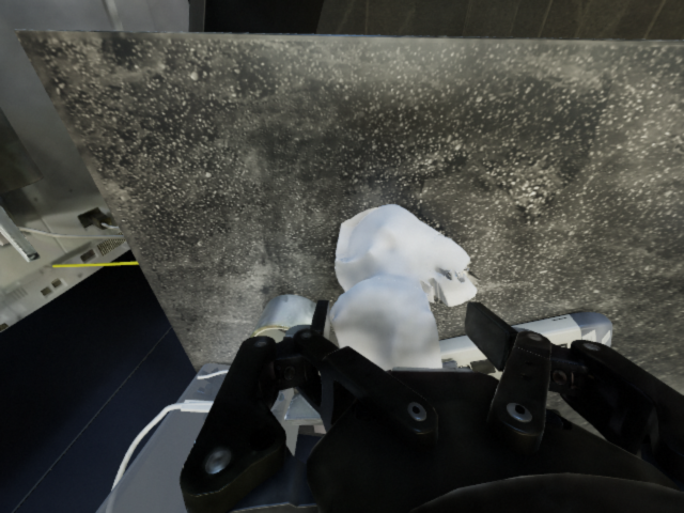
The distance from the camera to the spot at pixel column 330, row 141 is 0.20 metres.
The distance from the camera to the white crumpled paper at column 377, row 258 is 0.19 metres.
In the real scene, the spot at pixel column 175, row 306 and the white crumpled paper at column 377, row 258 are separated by 0.30 metres, point to point.
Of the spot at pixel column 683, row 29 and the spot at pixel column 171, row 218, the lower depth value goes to the spot at pixel column 171, row 218.
